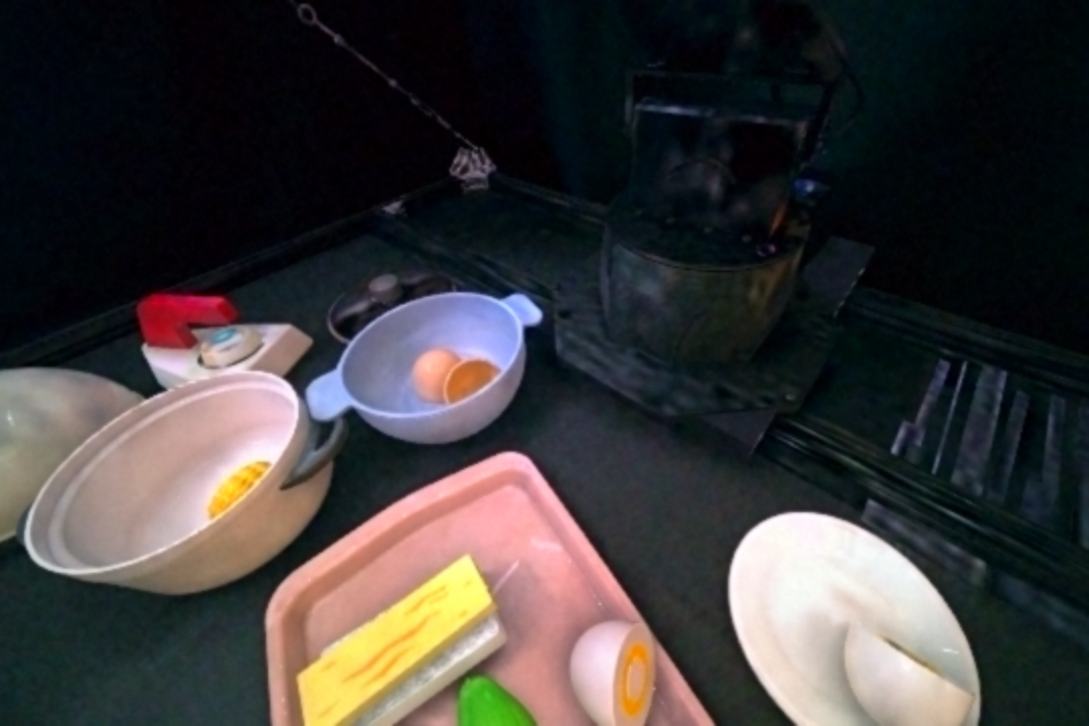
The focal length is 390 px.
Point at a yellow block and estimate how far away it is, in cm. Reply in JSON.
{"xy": [366, 652], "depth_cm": 15.7}
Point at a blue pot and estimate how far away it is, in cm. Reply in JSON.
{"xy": [420, 325], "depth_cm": 30.8}
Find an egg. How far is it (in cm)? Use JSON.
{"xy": [916, 692], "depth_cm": 14.0}
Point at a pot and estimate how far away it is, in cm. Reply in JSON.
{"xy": [93, 519], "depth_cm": 20.4}
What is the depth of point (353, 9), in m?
0.41
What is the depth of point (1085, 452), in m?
0.24
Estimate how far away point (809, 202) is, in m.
0.31
